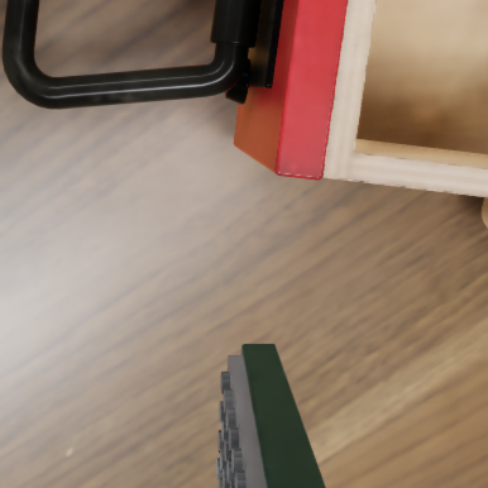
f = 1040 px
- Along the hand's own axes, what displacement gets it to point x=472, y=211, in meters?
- right by 0.116 m, then down by 0.049 m, then forward by 0.162 m
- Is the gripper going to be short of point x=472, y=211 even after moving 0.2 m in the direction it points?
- no
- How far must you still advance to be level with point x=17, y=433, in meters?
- approx. 0.123 m
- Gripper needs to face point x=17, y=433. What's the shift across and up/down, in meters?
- left by 0.023 m, then down by 0.103 m
